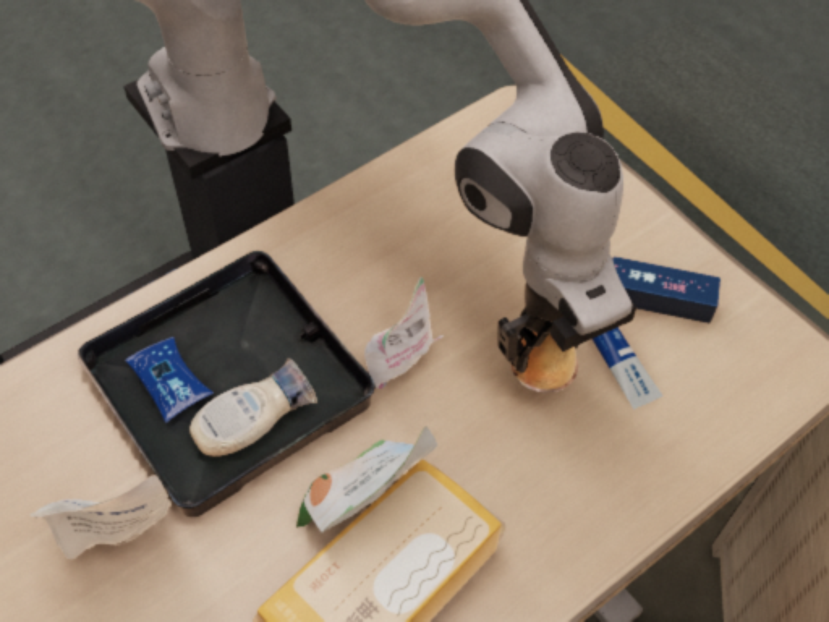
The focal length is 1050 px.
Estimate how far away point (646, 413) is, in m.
1.318
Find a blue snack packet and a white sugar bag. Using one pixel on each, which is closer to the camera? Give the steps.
Blue snack packet: pixel (167, 396), depth ≈ 129.2 cm
White sugar bag: pixel (107, 520), depth ≈ 111.2 cm
Compare the depths: 111.2 < 129.2
Answer: white sugar bag
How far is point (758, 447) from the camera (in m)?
1.294
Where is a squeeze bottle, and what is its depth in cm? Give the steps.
Pixel: (227, 410)
Opposite edges: (196, 442), (305, 377)
Size in the image = sqrt((305 - 196)^2 + (442 - 377)^2) = 127 px
Physical size ≈ 15.0 cm
Distance from the camera = focal length * physical size / size in the image = 1050 * 15.0 / 127 = 124.0 cm
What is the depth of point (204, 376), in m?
1.333
